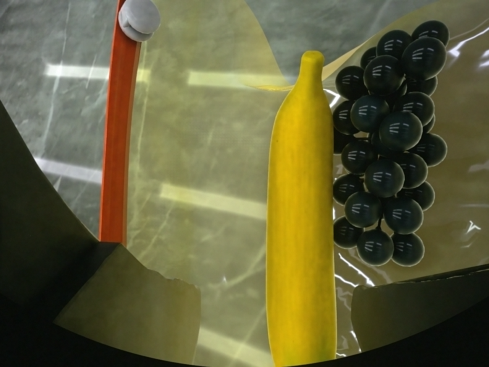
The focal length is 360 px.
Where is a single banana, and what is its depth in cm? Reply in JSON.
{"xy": [289, 265], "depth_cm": 18.1}
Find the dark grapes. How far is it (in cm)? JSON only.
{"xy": [406, 98], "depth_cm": 18.0}
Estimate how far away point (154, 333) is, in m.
0.06
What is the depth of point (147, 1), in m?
0.14
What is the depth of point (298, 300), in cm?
17.2
